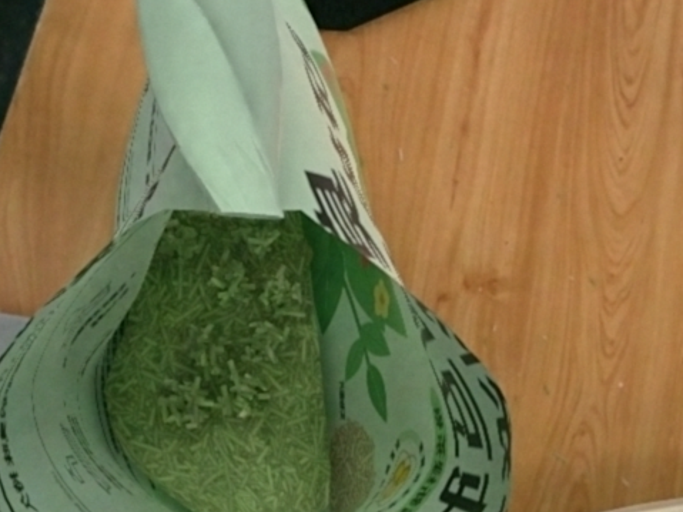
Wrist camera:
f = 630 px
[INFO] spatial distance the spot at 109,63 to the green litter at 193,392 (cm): 22
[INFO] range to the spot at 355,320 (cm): 24
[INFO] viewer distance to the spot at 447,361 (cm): 14
